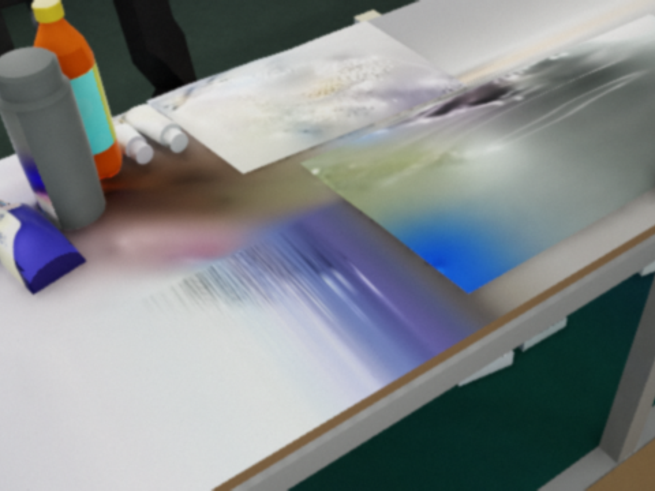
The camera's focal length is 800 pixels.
Q1. Camera distance of the flat whitish rectangle near <251, 100>, in centimetres? Just the number.
A1. 106.6

Q2. What is the distance between the camera and the blue package near <11, 228>, in centimetres? Just the number.
A2. 86.9

Q3. Depth of the flat glossy rectangle near <494, 142> from the viewer, in centimetres? Just the number.
A3. 96.0

Q4. Work out which of the white tube near <169, 139> and the grey flask near <56, 135> is closer to the camera.
A4. grey flask

Q5. Give me the range from the camera to pixel <63, 446>. In centimetres, please. Just the number.
A5. 71.8

Q6. Is pixel <622, 57> more distant from the camera than 300 cm?
A6. No

